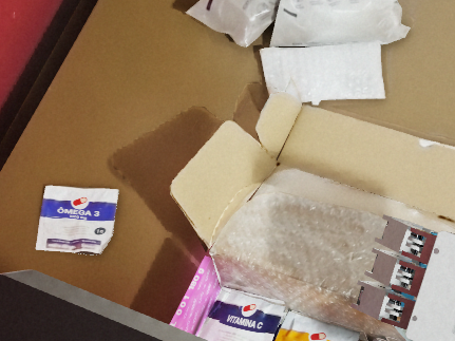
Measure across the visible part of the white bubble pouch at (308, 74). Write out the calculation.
Actual size ~ 14.0 cm
Opposite edges: (265, 77), (382, 71)
Apparent size = sqrt((382 - 265)**2 + (77 - 71)**2) = 117 px
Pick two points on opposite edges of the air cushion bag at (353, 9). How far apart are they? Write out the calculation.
Actual size ~ 15.0 cm
Opposite edges: (274, 23), (397, 2)
Apparent size = sqrt((397 - 274)**2 + (23 - 2)**2) = 125 px
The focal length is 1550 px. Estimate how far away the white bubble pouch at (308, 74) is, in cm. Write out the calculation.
Distance from the camera = focal length * actual size / apparent size = 1550 * 14.0 / 117 = 185.5 cm
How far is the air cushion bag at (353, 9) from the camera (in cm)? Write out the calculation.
Distance from the camera = focal length * actual size / apparent size = 1550 * 15.0 / 125 = 186.0 cm
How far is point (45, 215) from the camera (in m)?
1.818
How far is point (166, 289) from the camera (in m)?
1.749
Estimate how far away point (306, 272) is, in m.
1.641
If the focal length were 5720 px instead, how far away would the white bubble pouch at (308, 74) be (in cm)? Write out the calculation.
Distance from the camera = focal length * actual size / apparent size = 5720 * 14.0 / 117 = 684.4 cm
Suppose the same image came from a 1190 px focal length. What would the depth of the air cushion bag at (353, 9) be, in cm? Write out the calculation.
Distance from the camera = focal length * actual size / apparent size = 1190 * 15.0 / 125 = 142.8 cm
